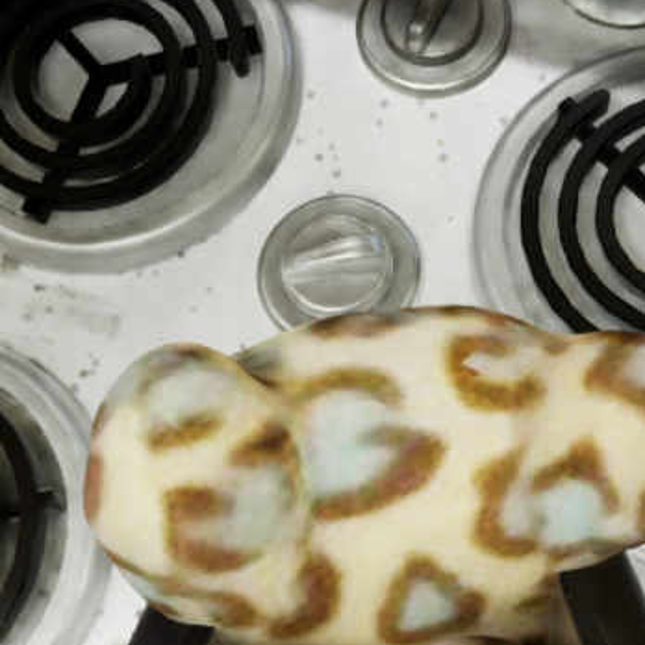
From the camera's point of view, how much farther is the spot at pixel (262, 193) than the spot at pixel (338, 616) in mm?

312 mm.

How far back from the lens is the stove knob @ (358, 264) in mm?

374 mm.

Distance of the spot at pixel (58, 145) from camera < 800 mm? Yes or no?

Yes.

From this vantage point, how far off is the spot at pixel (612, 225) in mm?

364 mm.

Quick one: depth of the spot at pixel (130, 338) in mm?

394 mm.

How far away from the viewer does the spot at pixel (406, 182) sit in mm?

397 mm.

